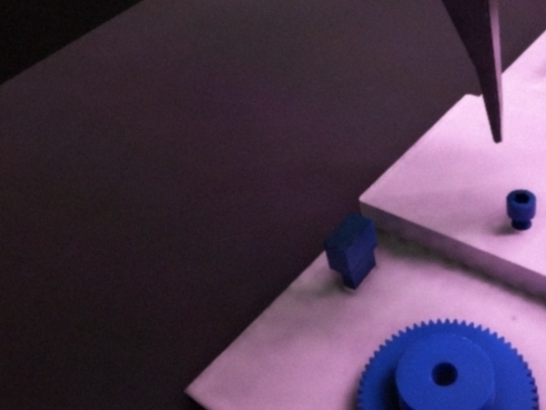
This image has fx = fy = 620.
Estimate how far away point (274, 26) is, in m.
0.532
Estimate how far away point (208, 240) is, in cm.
32.2
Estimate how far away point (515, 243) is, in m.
0.261
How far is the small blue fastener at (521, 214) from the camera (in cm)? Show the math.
True size ≈ 1.8 cm
Endpoints: (521, 189), (521, 231)
Apparent size = 231 - 189 = 42 px
Distance = focal length * true size / apparent size = 620 * 1.8 / 42 = 26.6 cm
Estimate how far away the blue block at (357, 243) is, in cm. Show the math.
True size ≈ 2.6 cm
Endpoints: (335, 271), (373, 224)
Apparent size = sqrt((373 - 335)^2 + (271 - 224)^2) = 60 px
Distance = focal length * true size / apparent size = 620 * 2.6 / 60 = 26.9 cm
